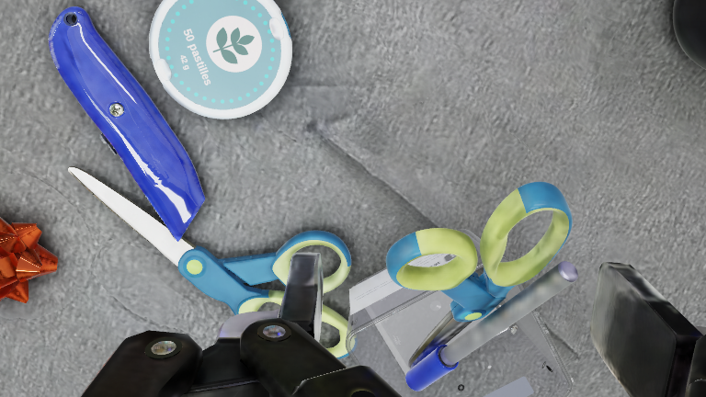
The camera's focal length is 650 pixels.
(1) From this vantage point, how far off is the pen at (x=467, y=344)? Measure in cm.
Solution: I'd estimate 37.5 centimeters.
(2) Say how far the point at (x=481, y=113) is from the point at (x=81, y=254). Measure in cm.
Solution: I'd say 26.3 centimeters.
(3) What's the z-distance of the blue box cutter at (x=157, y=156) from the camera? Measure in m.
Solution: 0.378 meters or so.
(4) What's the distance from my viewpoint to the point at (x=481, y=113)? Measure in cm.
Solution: Somewhere near 39.7 centimeters.
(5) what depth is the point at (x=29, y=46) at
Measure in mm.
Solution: Approximately 368 millimeters.
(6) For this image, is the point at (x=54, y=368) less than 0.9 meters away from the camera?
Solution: yes
